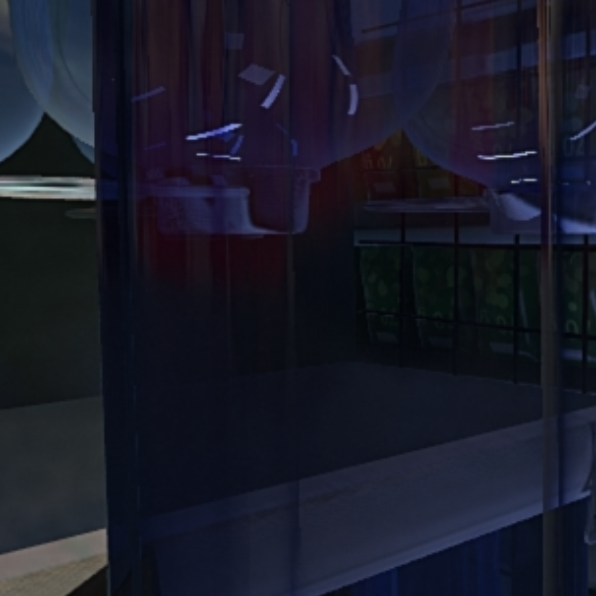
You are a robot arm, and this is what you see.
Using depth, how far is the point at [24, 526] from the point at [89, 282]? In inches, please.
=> 9.3
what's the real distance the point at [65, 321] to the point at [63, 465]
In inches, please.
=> 6.1
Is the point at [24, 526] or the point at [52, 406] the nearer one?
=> point at [24, 526]
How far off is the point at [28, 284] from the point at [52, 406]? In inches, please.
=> 2.6
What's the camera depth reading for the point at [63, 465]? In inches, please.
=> 13.8
